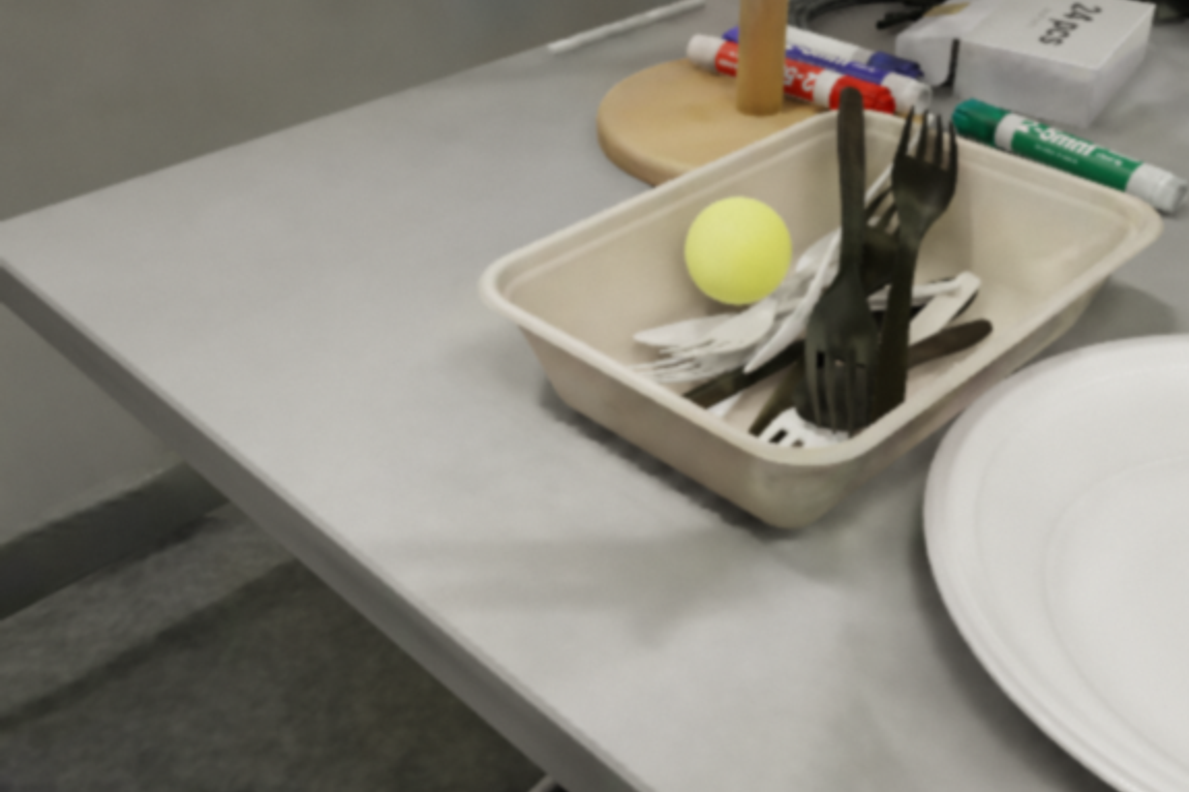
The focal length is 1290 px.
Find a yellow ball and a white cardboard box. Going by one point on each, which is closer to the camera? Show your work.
Yellow ball: at (751, 238), depth: about 46.6 cm
White cardboard box: at (1076, 34), depth: about 68.1 cm
Comparison: 46.6 < 68.1
Answer: yellow ball
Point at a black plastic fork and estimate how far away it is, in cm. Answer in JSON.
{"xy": [919, 180], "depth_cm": 49.9}
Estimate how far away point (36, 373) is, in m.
1.21
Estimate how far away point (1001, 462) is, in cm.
39.8
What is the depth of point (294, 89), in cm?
128.4
